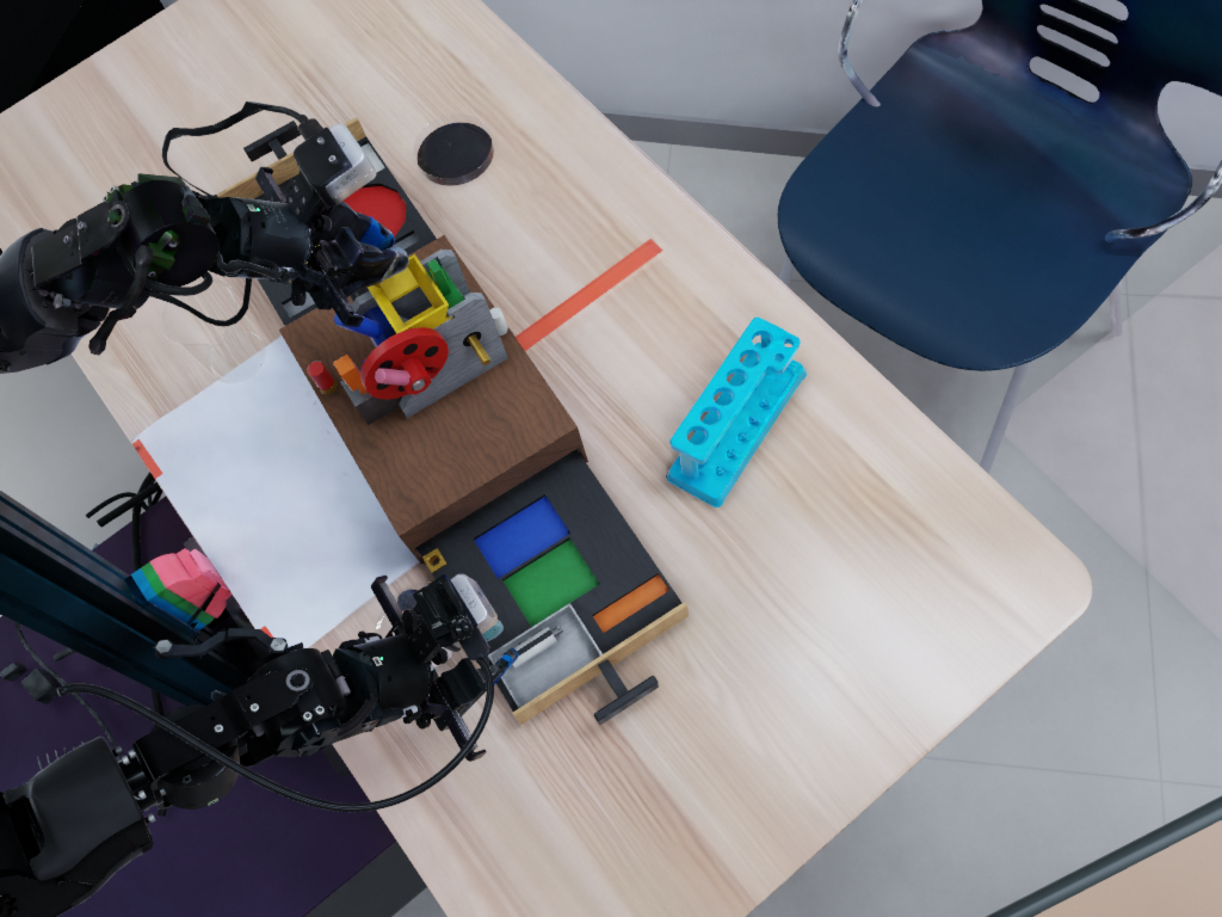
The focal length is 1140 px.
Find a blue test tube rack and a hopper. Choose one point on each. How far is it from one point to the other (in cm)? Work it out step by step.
Blue test tube rack: at (732, 418), depth ≈ 99.5 cm
Hopper: at (434, 313), depth ≈ 92.1 cm
Difference across the image ≈ 26.2 cm
Depth difference = 99.5 - 92.1 = 7.4 cm
Total distance = √(difference across the image² + depth difference²) = √(26.2² + 7.4²) = 27.2 cm
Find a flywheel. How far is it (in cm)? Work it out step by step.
Position in the image: (403, 351)
Edge pixels: (364, 385), (447, 344)
Apparent size = √((447 - 364)² + (385 - 344)²) = 93 px
True size ≈ 7.7 cm
Distance = focal length × true size / apparent size = 1140 × 7.7 / 93 = 94.4 cm
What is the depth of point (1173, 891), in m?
0.858
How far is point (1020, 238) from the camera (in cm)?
148.0
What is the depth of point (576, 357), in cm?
111.8
